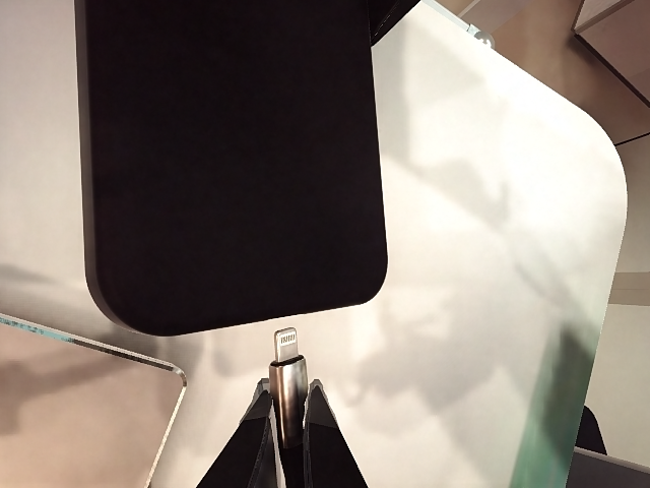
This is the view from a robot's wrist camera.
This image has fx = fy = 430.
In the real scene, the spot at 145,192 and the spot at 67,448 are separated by 10 cm, point to point.
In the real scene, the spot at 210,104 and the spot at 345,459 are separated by 7 cm, point to point.
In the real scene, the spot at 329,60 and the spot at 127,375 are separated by 11 cm, point to point.
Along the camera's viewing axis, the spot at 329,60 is 12 cm out.
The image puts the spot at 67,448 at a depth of 13 cm.
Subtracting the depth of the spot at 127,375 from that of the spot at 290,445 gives -4 cm.
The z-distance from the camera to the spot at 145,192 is 8 cm.
